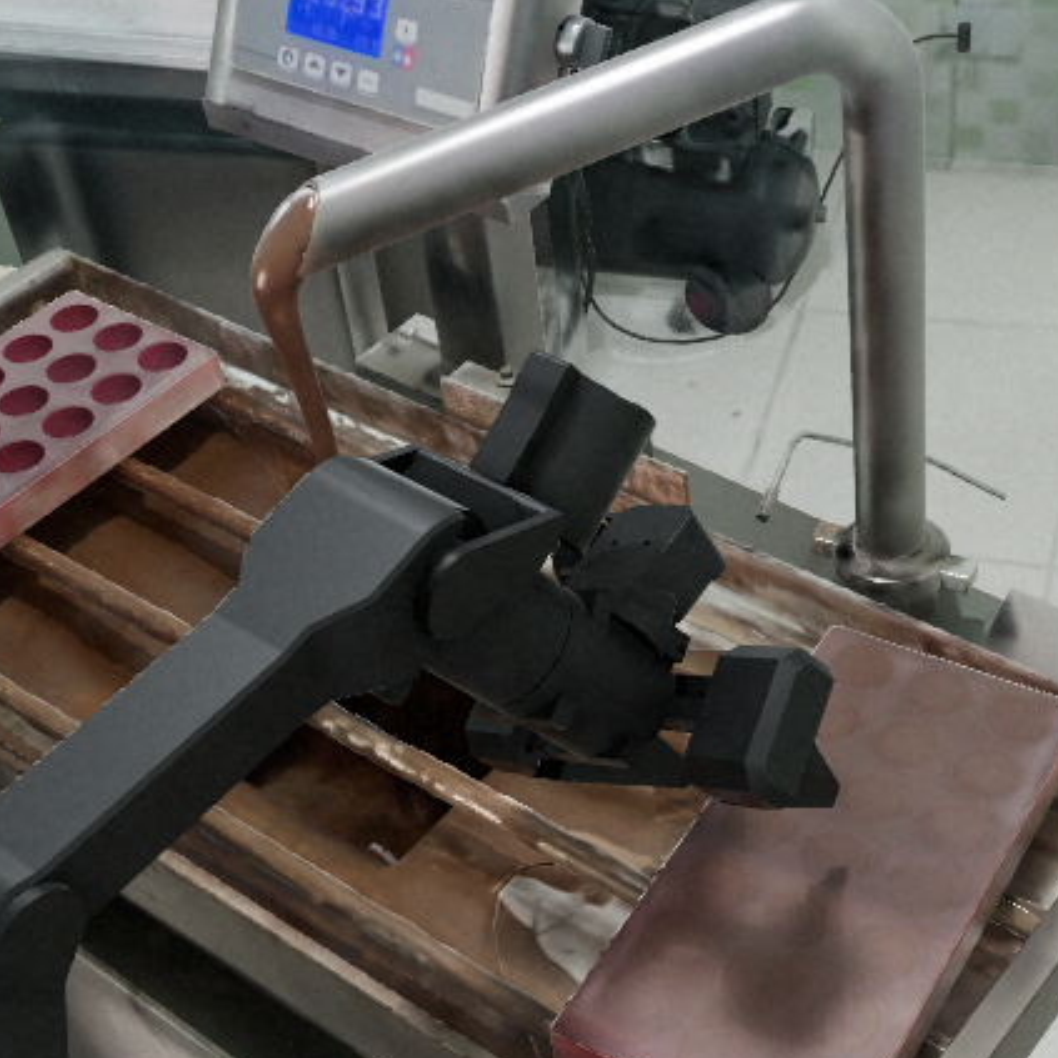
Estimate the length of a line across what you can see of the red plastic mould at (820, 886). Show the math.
True size ≈ 13.7 cm
Edges: (695, 819), (965, 964)
Size in pixels = √((965 - 695)² + (964 - 819)²) = 306 px
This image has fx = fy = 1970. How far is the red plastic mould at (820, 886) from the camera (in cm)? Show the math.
Distance from the camera = focal length · true size / size in pixels = 1970 · 13.7 / 306 = 88.2 cm
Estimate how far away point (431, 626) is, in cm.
69.3
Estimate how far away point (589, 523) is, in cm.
76.9
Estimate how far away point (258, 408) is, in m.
1.204
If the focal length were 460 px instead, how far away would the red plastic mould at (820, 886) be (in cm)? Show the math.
Distance from the camera = focal length · true size / size in pixels = 460 · 13.7 / 306 = 20.6 cm
